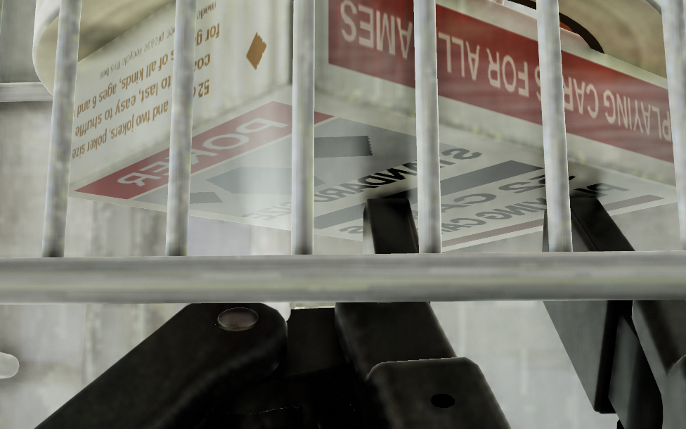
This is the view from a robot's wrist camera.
> Estimate how far from the lens the spot at <535, 46> is. Reply in plain English.
The spot at <535, 46> has a depth from the camera of 13.9 cm.
> Is the spot at <585, 169> at a shallower depth than the spot at <130, 323>? Yes or no?
yes
> Between the spot at <598, 143> and the spot at <585, 169>, what's the distance? Reply in plain English.
The actual distance between the spot at <598, 143> and the spot at <585, 169> is close to 0.4 cm.
> Farther one, the spot at <598, 143> or the spot at <375, 278>? Reply in plain English.
Given the spot at <598, 143> and the spot at <375, 278>, the farther one from the lens is the spot at <598, 143>.
> How far does the spot at <123, 52> lie from the point of view of this shot? Reply in plain English.
The camera is separated from the spot at <123, 52> by 14.1 cm.
> i need the depth for the spot at <474, 196>
Reply in plain English.
The camera sees the spot at <474, 196> at a depth of 16.1 cm.
> What's the distance between the spot at <375, 278> and the spot at <535, 46>? Reply in plain English.
Going straight from the spot at <375, 278> to the spot at <535, 46> covers 5.7 cm.
